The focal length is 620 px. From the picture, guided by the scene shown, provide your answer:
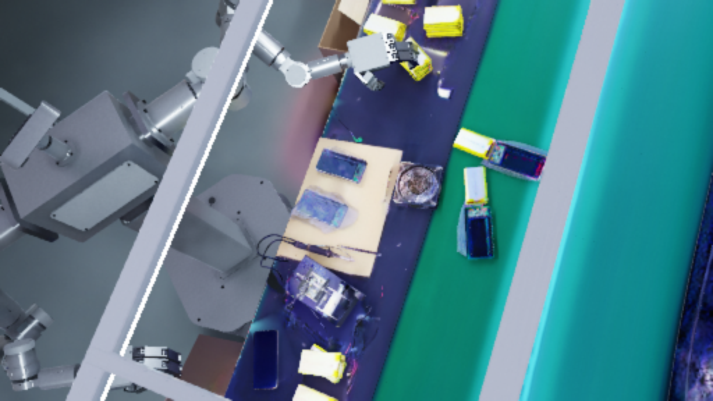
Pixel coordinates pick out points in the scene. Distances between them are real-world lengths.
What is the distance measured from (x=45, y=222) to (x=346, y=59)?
0.877m

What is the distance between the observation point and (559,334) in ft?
5.350

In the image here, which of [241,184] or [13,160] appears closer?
[13,160]

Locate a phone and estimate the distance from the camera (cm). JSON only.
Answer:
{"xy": [266, 362], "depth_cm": 178.0}

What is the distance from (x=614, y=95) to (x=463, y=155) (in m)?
0.469

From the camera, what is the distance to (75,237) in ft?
5.232

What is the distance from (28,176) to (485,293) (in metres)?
1.201

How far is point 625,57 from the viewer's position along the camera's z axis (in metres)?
1.829

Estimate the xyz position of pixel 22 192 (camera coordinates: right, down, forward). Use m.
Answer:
(-0.782, -0.018, 1.449)

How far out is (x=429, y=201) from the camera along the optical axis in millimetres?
1788

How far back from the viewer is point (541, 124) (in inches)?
71.87

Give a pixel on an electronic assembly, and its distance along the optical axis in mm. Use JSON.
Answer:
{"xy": [482, 242], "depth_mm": 1747}

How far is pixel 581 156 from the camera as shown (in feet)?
2.097

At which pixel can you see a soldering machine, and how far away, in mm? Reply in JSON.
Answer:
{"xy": [307, 287], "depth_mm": 1762}

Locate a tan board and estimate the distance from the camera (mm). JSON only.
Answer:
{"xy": [369, 227], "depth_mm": 1843}

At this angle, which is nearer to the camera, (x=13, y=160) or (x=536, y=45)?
(x=13, y=160)

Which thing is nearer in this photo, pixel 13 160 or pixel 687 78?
pixel 13 160

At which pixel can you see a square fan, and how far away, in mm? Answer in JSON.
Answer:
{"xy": [424, 184], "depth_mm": 1811}

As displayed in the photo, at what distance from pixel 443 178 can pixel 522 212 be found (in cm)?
25.1

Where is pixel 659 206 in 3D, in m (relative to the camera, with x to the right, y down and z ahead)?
(0.821, 0.017, 1.673)

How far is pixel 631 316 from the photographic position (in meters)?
1.603

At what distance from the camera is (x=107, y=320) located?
89.2 cm

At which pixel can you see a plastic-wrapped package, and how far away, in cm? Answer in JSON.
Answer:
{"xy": [332, 212], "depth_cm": 186.4}
